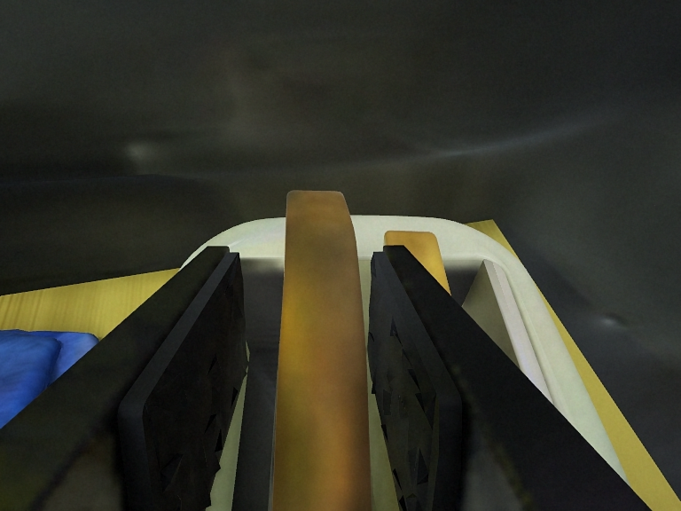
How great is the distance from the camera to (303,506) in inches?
2.36

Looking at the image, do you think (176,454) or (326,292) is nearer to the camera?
(176,454)

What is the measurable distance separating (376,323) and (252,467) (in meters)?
0.129

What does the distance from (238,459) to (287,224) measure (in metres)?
0.122

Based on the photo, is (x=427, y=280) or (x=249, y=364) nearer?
(x=427, y=280)

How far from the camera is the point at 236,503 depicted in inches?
6.20

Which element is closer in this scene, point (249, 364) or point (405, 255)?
point (405, 255)

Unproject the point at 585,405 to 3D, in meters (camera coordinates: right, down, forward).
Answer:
(0.070, 0.043, 0.118)

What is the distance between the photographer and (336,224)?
0.291 ft

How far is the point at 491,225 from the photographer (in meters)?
0.399

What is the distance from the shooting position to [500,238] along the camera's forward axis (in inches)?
15.30

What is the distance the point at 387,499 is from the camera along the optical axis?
3.95 inches

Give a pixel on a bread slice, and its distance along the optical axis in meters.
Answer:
(312, 428), 0.064 meters

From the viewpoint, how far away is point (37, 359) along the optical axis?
268mm

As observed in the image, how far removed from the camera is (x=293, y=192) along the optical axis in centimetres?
10.6

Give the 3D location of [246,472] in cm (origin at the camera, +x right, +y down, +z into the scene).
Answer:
(-3.8, 8.6, 16.5)
